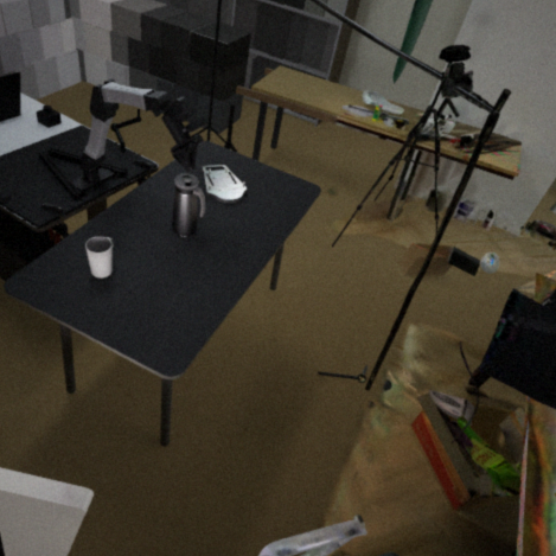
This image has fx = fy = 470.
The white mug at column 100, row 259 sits 5.1 feet from the camera.
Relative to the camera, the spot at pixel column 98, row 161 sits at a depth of 6.3 feet.
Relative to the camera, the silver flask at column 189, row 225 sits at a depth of 6.0 feet.
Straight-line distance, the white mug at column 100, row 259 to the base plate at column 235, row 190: 2.5 feet.
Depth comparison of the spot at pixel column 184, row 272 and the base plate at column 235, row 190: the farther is the base plate at column 235, row 190.
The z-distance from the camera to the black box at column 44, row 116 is 7.3 feet.
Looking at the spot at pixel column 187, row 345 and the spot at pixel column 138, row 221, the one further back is the spot at pixel column 138, row 221.
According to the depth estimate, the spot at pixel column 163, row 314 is 5.1 feet from the camera.
